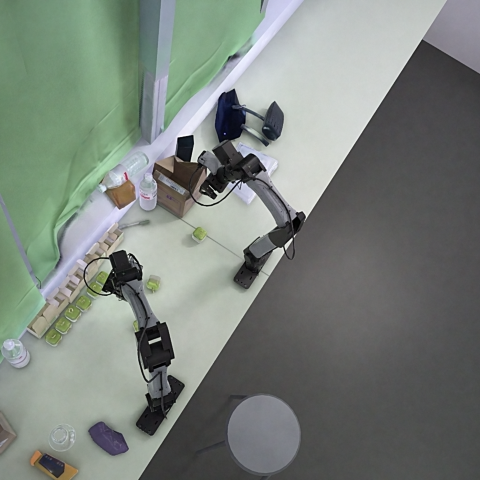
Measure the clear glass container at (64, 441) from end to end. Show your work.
Real size: about 8.2 cm
Endpoints: (48, 437), (75, 437)
Size in pixels = 75 - 48 = 27 px
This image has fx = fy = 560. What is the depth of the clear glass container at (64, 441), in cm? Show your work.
Distance = focal length * real size / size in pixels = 560 * 8.2 / 27 = 170.1 cm
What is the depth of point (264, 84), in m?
2.546
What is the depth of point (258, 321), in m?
2.860
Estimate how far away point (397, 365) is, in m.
2.902
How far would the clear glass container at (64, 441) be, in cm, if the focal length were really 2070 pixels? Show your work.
Distance = focal length * real size / size in pixels = 2070 * 8.2 / 27 = 628.7 cm
